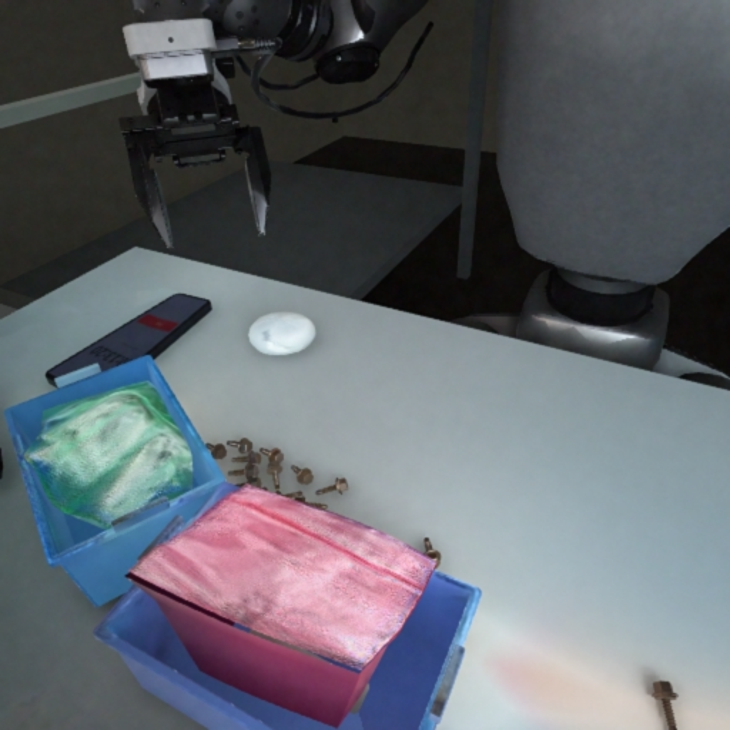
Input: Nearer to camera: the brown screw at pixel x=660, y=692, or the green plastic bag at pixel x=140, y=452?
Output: The brown screw.
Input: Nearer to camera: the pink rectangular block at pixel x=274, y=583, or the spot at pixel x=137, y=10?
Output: The pink rectangular block at pixel x=274, y=583.
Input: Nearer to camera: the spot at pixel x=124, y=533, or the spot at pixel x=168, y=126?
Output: The spot at pixel x=124, y=533.
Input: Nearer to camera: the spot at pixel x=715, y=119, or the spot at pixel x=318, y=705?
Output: The spot at pixel x=318, y=705.
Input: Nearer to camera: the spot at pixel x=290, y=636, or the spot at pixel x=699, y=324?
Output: The spot at pixel x=290, y=636.
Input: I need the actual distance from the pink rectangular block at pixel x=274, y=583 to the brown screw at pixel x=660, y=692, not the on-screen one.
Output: 0.179 metres.
